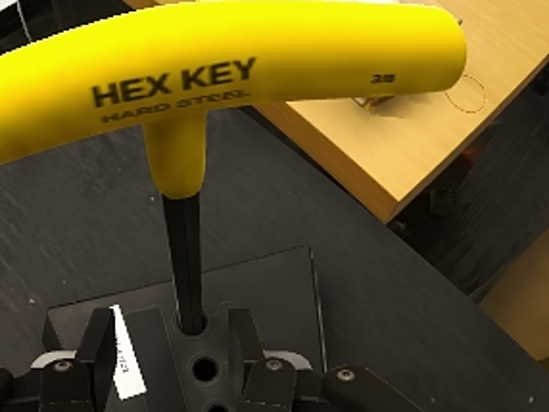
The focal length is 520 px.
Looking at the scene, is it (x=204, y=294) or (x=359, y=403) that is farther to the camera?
(x=204, y=294)

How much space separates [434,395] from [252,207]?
152mm

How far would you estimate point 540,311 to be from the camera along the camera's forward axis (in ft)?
1.67

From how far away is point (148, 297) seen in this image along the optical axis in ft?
0.76

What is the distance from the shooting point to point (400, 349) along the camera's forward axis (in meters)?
0.28

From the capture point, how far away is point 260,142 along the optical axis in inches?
13.36

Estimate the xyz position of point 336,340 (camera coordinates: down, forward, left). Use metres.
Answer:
(0.072, 0.278, -0.035)

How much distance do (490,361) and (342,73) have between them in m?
0.24

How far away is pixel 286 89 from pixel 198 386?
16.3 cm

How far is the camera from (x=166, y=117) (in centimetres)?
9.6

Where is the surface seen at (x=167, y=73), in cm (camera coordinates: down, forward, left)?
(-2.2, 8.5, 1.8)

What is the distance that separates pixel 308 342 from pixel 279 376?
115 millimetres

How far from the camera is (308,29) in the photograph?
0.300ft

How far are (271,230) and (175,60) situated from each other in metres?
0.23

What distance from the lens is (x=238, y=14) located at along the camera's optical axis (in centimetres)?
8.8

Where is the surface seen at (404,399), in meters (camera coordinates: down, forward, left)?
(0.044, 0.114, -0.031)

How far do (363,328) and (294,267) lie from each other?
66 millimetres

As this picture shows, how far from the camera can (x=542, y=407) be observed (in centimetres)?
27.0

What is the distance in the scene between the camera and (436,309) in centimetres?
29.4
